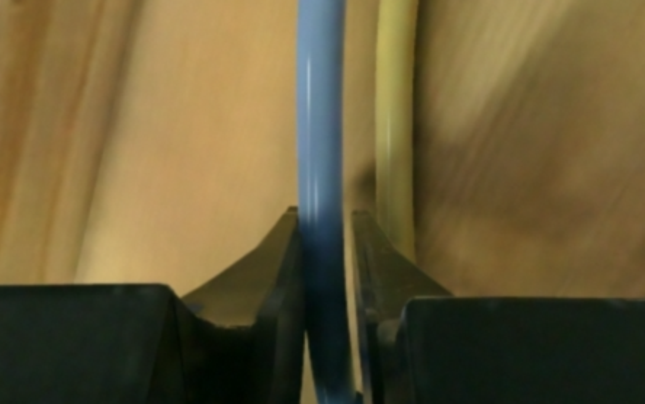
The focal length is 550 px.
Question: I wonder if the yellow hanger at x=390, y=130 is further away from the camera than the spot at x=201, y=243.
Answer: no

Question: Which of the spot at x=238, y=108 and the spot at x=637, y=45 is at the greater distance from the camera?
Answer: spot at x=238, y=108

Question: For the spot at x=430, y=301 and the spot at x=606, y=112, whose distance to the camera is larger?
Answer: spot at x=606, y=112

